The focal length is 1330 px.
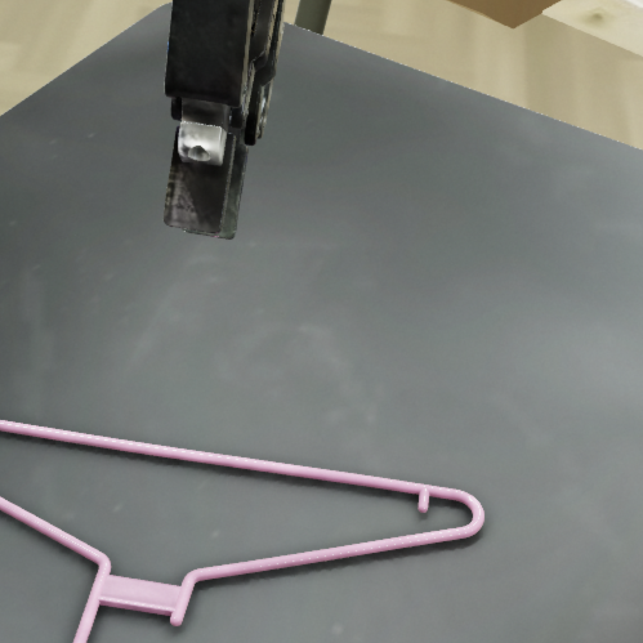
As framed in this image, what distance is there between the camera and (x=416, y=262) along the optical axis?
3.339 feet

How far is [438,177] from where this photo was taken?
1.105 metres

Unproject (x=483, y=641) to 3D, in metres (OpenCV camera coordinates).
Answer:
(0.093, 0.184, 0.762)

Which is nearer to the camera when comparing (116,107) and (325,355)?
(325,355)

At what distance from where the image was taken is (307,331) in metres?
0.948

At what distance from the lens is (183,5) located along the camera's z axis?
46.0 cm

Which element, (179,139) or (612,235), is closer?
(179,139)

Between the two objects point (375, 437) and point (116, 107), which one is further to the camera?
point (116, 107)

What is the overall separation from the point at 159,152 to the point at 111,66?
0.456 feet

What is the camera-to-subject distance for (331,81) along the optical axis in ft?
3.944

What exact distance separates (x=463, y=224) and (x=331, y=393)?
22.6 cm

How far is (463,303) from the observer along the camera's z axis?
0.986 m

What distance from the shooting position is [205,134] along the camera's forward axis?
0.485m

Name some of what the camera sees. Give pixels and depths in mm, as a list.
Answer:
- pink clothes hanger (157,599): 757 mm

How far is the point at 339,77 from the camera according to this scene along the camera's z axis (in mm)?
1208

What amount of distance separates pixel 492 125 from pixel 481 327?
0.272 m

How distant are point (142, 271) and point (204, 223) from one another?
0.493 m

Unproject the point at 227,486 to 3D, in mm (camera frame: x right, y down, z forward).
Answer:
(-59, 103, 833)
